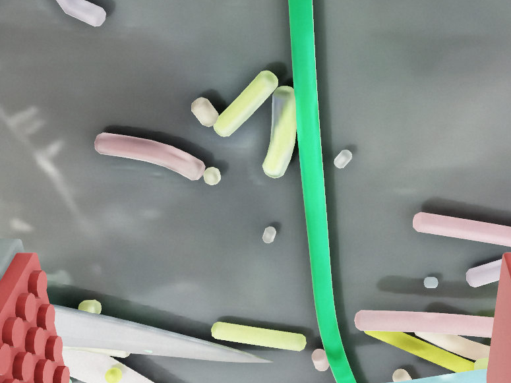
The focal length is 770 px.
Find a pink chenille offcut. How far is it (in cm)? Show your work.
Pixel: (177, 155)
Edges: (96, 138), (205, 169)
Apparent span = sqrt((205 - 96)**2 + (169 - 138)**2) = 113 px
True span ~ 3.5 cm
Depth = focal length * true span / apparent span = 770 * 3.5 / 113 = 23.8 cm
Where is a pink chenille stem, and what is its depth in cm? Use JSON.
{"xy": [439, 324], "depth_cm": 26.6}
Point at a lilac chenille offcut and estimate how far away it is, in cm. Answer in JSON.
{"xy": [68, 3], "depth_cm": 21.8}
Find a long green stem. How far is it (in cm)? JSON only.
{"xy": [329, 327], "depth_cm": 27.8}
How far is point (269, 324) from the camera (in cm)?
28.7
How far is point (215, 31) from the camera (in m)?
0.228
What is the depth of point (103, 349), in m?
0.285
